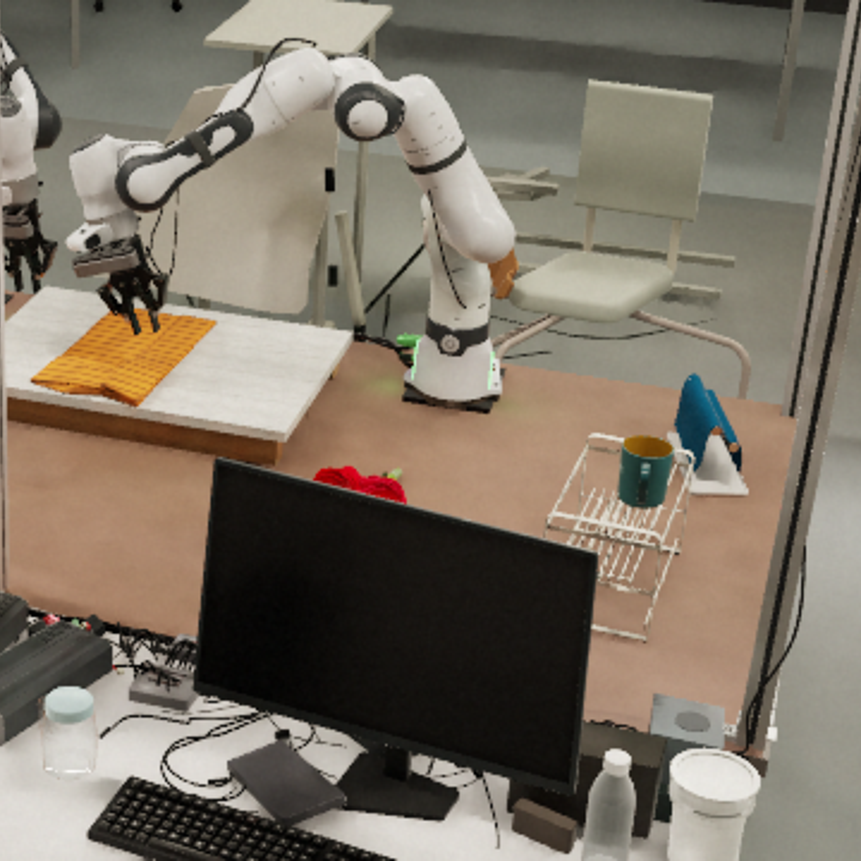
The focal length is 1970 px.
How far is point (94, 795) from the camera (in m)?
2.597
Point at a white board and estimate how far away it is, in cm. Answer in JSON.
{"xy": [261, 400], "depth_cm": 352.4}
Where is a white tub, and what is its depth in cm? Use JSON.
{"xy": [699, 811], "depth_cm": 243.4}
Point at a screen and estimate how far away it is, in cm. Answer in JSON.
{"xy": [386, 630], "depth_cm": 242.6}
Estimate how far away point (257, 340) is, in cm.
376.6
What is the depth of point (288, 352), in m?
3.720
